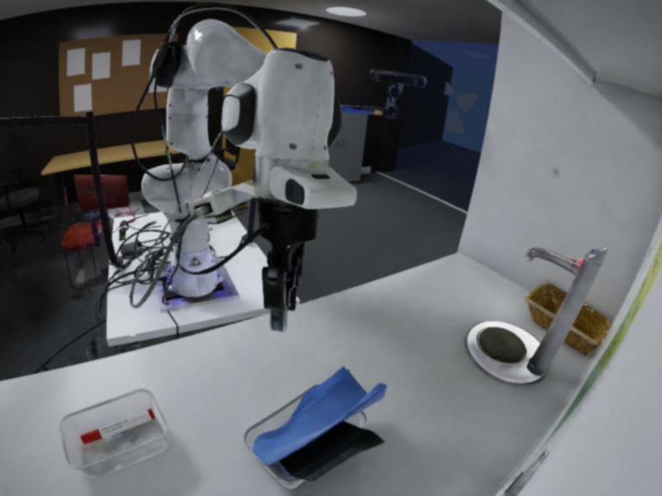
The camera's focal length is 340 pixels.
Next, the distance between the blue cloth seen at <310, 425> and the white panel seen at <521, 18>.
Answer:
about 26.2 inches
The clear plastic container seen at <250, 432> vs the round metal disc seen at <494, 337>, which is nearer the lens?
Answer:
the clear plastic container
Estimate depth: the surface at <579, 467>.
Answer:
about 3.5 inches
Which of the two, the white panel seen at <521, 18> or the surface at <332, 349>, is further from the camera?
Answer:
the surface at <332, 349>
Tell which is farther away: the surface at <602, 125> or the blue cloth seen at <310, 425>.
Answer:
the surface at <602, 125>
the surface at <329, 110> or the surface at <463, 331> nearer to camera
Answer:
the surface at <329, 110>
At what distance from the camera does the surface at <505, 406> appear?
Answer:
about 21.3 inches
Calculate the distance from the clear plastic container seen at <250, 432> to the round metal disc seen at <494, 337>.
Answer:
about 22.4 inches
